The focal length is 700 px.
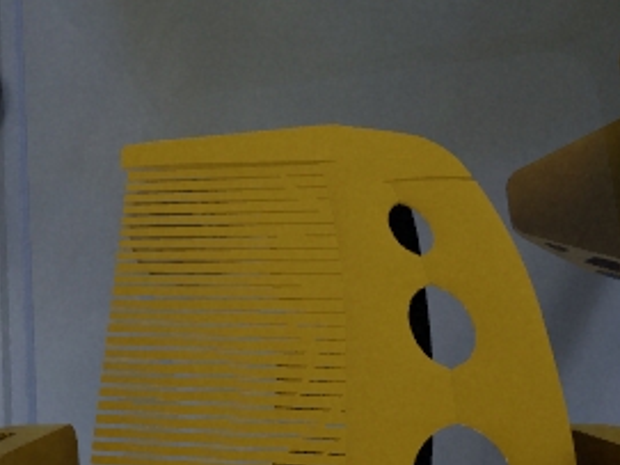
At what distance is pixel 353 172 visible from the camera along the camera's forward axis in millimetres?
88

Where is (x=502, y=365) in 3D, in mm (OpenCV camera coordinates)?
(21, 15, 77)

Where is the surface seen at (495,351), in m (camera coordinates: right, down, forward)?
(0.020, 0.013, 0.078)

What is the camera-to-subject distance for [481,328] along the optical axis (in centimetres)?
7.9

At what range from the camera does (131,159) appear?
0.308 feet

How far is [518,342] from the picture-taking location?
0.255 ft

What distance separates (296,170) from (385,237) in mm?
15

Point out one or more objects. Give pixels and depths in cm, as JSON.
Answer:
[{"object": "yellow comb", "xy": [509, 395], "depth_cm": 7.6}]

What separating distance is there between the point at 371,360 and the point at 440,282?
0.48 inches

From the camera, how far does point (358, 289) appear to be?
0.271ft

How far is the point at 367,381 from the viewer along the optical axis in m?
0.079

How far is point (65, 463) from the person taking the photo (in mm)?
76

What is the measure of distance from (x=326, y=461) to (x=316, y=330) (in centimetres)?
1.5

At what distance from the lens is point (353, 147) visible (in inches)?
3.49

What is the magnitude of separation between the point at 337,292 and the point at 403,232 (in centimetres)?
8.4
